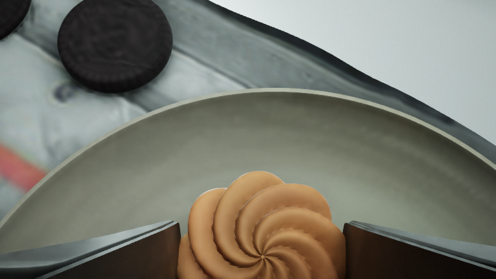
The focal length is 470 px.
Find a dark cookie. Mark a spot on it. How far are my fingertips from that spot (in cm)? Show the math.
Where the fingertips would meet: pixel (256, 236), depth ≈ 11.0 cm
Dark cookie: pixel (105, 62), depth ≈ 17.5 cm
Ahead = object depth − fingertip depth = 17.5 − 11.0 = 6.5 cm
Right of the fingertips ≈ -5.5 cm
Down from the fingertips ≈ -5.2 cm
Distance = √(ahead² + right² + down²) = √(6.5² + (-5.5)² + (-5.2)²) = 10.0 cm
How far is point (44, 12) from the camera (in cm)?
19.6
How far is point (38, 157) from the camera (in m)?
0.173
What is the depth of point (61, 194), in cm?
14.9
